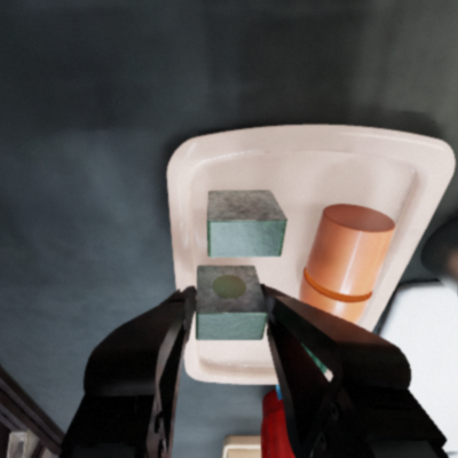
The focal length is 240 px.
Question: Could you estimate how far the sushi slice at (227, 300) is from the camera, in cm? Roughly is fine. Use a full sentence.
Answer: Looking through the camera, the sushi slice at (227, 300) is about 12 cm away.

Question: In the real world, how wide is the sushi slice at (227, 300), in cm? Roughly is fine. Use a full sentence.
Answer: The sushi slice at (227, 300) measures 4 cm across.

